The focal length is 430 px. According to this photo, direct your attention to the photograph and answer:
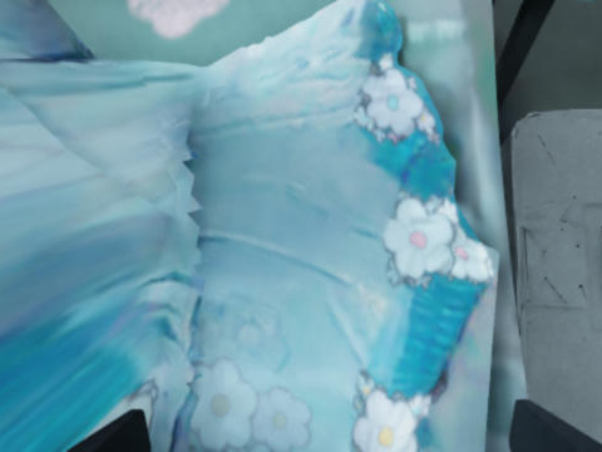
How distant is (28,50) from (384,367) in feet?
0.38

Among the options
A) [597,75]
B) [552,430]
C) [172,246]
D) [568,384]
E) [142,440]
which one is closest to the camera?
[552,430]

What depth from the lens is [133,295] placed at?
0.12m

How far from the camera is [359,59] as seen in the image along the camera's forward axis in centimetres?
13.8

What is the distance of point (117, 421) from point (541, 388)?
65.4cm

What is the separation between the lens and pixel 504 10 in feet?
3.20

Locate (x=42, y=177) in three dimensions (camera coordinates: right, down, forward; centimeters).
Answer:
(-4.9, -0.9, 8.5)

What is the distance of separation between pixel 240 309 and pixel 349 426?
0.04 m

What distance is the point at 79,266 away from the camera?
9.7cm

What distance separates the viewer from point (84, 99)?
9.6 centimetres

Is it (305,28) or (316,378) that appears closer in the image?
(316,378)

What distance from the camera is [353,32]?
14.0 cm

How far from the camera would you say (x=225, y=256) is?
13.2 centimetres

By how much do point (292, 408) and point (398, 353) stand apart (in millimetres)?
33

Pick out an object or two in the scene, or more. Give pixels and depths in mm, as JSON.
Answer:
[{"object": "light blue floral garment", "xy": [319, 357], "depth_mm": 120}]

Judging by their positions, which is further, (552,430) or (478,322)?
(478,322)

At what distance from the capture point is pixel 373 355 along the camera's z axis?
117 millimetres

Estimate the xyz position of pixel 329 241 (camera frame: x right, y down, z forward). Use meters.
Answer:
(0.008, 0.005, 0.126)
